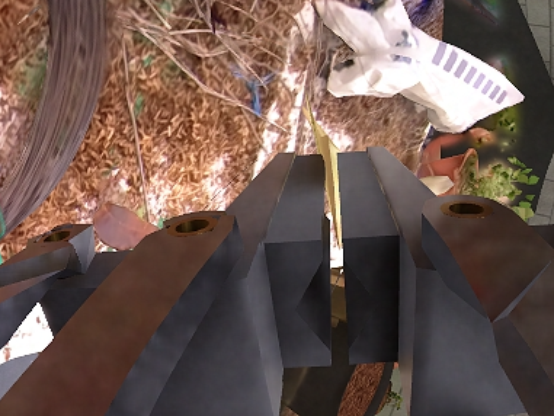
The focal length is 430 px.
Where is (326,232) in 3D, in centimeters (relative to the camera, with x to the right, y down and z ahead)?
(1.2, 0.6, 10.2)

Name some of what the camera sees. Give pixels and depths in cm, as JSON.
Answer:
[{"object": "wire coil", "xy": [37, 160], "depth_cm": 26.6}, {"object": "white plastic bag", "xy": [378, 45], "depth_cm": 49.9}]

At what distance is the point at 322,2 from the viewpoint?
46.3 centimetres

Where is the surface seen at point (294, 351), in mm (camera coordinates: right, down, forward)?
(2, 21, 61)

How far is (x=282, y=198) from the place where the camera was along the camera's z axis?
74 mm

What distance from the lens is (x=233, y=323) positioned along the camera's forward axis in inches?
1.79

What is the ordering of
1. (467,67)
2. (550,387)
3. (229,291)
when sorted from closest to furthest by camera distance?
1. (550,387)
2. (229,291)
3. (467,67)

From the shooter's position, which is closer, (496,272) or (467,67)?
(496,272)

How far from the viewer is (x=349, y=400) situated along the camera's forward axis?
1763 millimetres

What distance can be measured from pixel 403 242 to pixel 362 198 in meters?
0.02

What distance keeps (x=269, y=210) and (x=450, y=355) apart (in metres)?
0.03

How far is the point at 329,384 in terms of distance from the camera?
1.62m

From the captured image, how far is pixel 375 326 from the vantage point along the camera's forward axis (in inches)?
2.30

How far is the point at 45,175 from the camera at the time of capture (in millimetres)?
274

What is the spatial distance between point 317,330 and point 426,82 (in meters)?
0.58

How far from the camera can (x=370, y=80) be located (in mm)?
497

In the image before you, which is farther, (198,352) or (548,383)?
(198,352)
